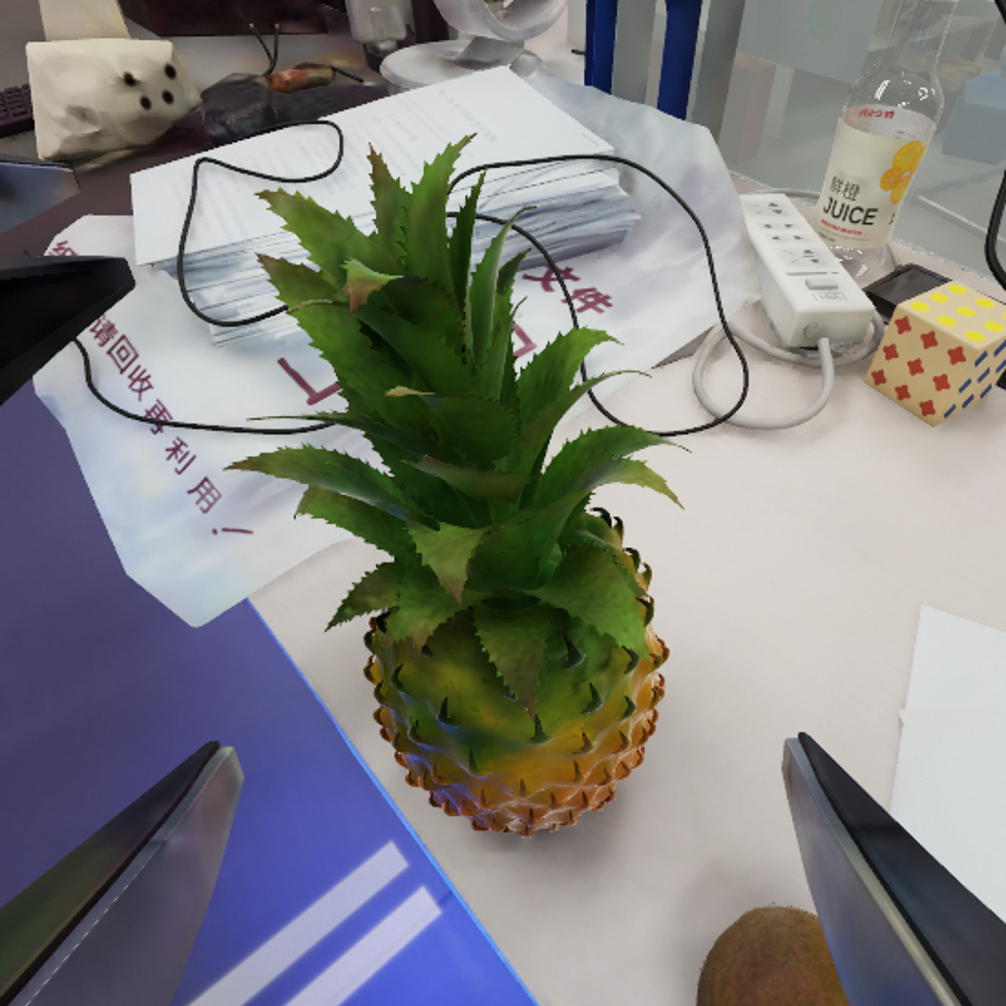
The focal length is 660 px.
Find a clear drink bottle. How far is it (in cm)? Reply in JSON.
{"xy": [895, 103], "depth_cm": 43.5}
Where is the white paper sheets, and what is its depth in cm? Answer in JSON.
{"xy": [955, 674], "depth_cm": 30.5}
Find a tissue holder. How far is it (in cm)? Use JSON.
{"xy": [73, 70], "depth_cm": 59.9}
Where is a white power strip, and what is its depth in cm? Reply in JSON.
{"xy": [842, 309], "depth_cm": 42.0}
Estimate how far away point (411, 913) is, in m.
0.904
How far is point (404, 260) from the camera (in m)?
0.121
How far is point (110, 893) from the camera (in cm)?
7.8
